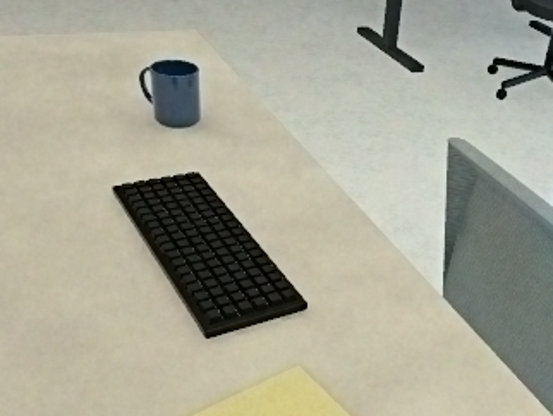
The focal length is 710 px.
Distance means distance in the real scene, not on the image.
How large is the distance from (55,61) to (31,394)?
93.4cm

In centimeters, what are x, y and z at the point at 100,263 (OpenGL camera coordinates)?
(-21.6, -7.4, -95.0)

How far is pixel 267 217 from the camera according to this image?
1059mm

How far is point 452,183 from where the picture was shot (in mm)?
1174

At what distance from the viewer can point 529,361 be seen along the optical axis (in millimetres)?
1090

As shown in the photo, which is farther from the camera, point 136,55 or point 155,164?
point 136,55

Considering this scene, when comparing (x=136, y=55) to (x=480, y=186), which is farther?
(x=136, y=55)

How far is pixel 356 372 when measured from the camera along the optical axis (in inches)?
30.69

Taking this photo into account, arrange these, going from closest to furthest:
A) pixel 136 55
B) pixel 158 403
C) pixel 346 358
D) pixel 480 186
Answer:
pixel 158 403
pixel 346 358
pixel 480 186
pixel 136 55

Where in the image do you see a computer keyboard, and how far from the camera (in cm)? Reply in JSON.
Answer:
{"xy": [172, 229], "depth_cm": 98.8}

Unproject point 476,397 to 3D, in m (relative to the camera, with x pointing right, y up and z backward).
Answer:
(0.220, -0.210, -0.743)

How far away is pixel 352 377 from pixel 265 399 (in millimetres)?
103

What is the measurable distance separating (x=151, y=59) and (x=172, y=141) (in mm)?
389

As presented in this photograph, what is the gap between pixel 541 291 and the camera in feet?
3.385

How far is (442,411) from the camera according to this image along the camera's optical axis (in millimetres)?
726

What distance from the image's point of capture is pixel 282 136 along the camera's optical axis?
129.7cm

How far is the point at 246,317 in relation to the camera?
0.843 m

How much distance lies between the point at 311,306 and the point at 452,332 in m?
0.178

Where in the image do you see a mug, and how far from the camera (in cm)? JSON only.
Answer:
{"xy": [181, 85], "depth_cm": 126.0}
